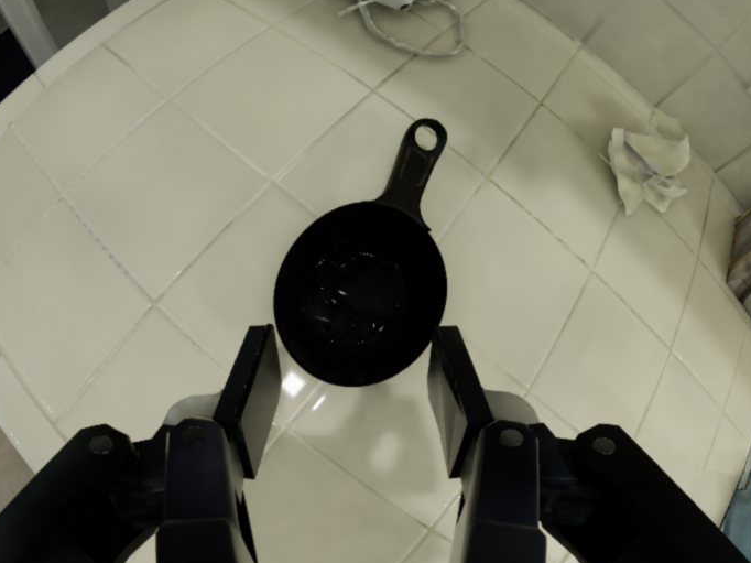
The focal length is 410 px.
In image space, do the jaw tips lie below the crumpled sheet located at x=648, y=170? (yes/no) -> Yes.
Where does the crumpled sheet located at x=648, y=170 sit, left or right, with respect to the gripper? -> Hmm, right.
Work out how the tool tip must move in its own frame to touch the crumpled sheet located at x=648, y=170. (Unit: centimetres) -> The hand-frame displacement from the fingertips to the crumpled sheet located at x=648, y=170 is 28.0 centimetres to the right, 1.3 centimetres up and 23.5 centimetres forward.
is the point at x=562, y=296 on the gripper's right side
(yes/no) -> Yes
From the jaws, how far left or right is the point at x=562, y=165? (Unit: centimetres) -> Roughly 17.2 centimetres to the right for the point at x=562, y=165.
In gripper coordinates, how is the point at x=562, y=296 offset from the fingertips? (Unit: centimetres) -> In gripper coordinates, the offset from the fingertips to the point at x=562, y=296 is 15.0 centimetres to the right, 6.9 centimetres down and 14.4 centimetres forward.
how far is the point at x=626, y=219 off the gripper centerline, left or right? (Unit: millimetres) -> It's 235 millimetres to the right.
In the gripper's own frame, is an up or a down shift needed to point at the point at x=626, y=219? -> In the end effector's frame, the vertical direction toward the point at x=626, y=219 is down.
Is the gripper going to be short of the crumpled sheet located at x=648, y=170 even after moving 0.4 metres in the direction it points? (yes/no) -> No
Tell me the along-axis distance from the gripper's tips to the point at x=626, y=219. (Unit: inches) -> 7.8 inches from the fingertips.
